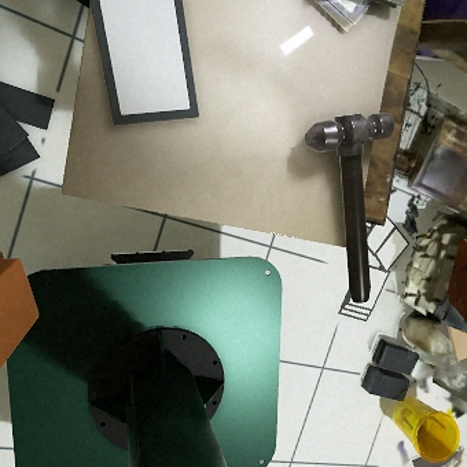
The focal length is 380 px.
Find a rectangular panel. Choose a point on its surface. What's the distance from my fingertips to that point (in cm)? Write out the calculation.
Where the fingertips would meet: at (239, 278), depth: about 6.6 cm
Rectangular panel: at (146, 41), depth: about 29.0 cm
Ahead = object depth - fingertip depth = 29.0 - 6.6 = 22.4 cm
Right of the fingertips: about -7.7 cm
Down from the fingertips: about -15.0 cm
Straight-line distance = sqrt(ahead^2 + right^2 + down^2) = sqrt(22.4^2 + (-7.7)^2 + (-15.0)^2) = 28.0 cm
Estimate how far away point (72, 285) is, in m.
0.647
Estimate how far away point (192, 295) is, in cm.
72.3
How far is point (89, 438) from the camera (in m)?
0.698
